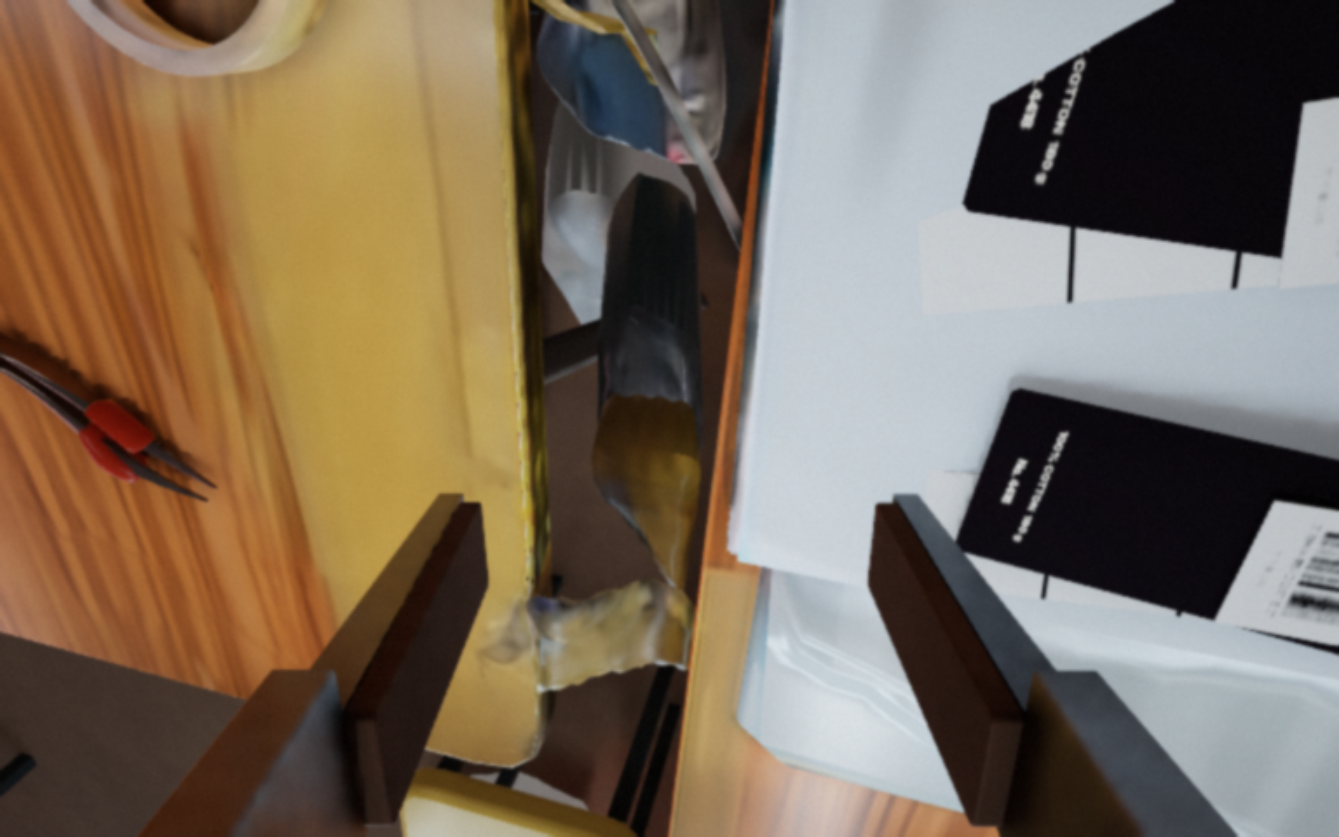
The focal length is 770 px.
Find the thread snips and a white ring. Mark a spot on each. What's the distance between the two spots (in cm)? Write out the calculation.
Thread snips: pixel (95, 422), depth ≈ 29.6 cm
White ring: pixel (140, 32), depth ≈ 21.5 cm
Difference across the image ≈ 13.1 cm
Depth difference = 29.6 - 21.5 = 8.1 cm
Distance = sqrt(difference across the image^2 + depth difference^2) = sqrt(13.1^2 + 8.1^2) = 15.4 cm
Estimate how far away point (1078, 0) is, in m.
0.145
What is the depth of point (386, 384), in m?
0.270
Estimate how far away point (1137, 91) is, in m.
0.149
